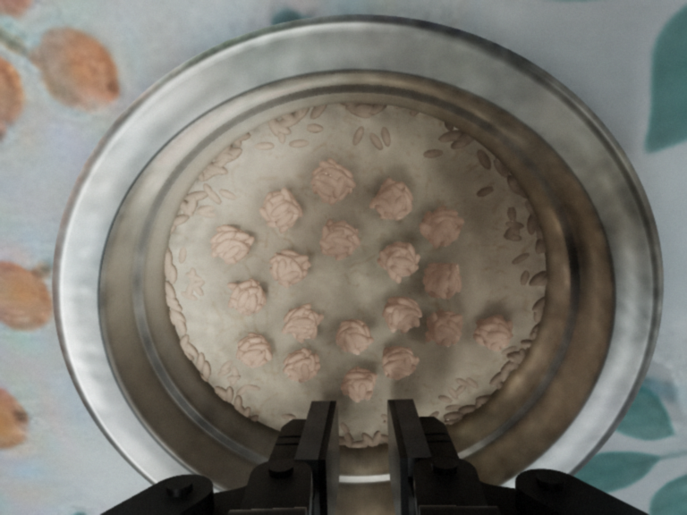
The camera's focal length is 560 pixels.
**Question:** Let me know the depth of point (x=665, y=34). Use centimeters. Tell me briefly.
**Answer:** Maybe 13.8 cm.

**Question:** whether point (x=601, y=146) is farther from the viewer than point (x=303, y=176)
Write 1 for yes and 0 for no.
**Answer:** 0

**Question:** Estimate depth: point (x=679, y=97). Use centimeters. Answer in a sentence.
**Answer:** The camera is 14.4 cm from point (x=679, y=97).

